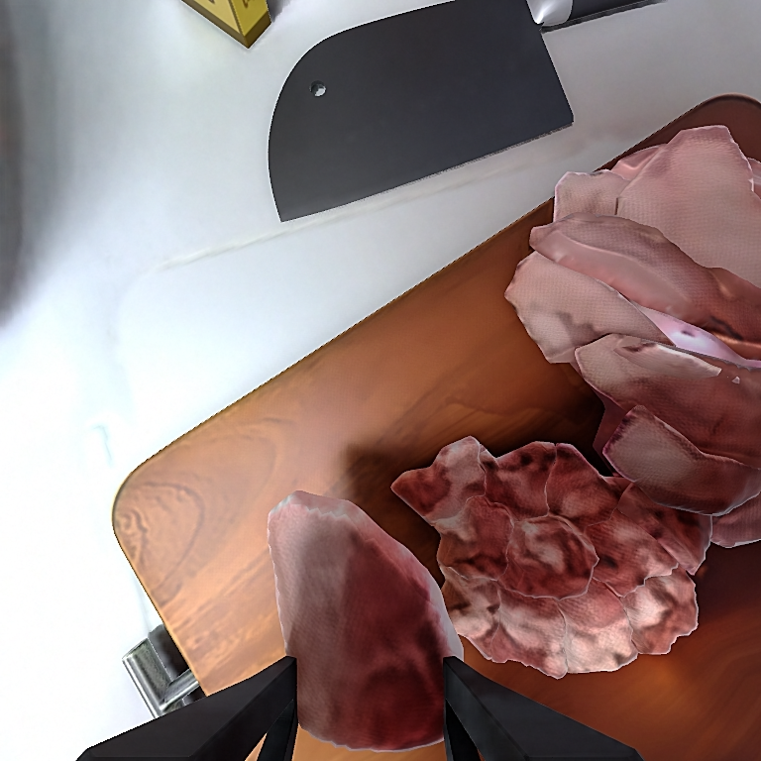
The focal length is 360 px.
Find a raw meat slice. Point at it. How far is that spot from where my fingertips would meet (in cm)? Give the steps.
Where the fingertips would meet: pixel (371, 669), depth ≈ 12.1 cm
Raw meat slice: pixel (343, 568), depth ≈ 11.0 cm
Ahead = object depth − fingertip depth = 11.0 − 12.1 = -1.1 cm
Right of the fingertips ≈ -0.8 cm
Down from the fingertips ≈ -4.0 cm
Distance = √(ahead² + right² + down²) = √((-1.1)² + (-0.8)² + (-4.0)²) = 4.2 cm
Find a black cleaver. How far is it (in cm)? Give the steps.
Pixel: (375, 77)
Edge pixels: (428, 6), (479, 157)
Size in pixels = √((479 − 428)² + (157 − 6)²) = 159 px
True size ≈ 9.4 cm
Depth = focal length × true size ÷ size in pixels = 360 × 9.4 ÷ 159 = 21.3 cm
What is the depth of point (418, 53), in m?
0.210
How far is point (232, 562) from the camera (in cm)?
16.9
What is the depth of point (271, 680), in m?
0.089
